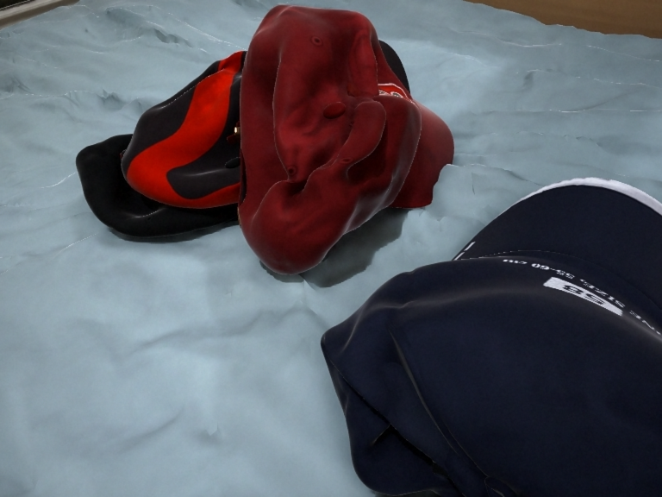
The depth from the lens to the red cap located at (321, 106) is 26 centimeters.
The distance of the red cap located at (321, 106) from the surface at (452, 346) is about 18 centimeters.
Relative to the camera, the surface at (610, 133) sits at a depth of 33 centimeters.
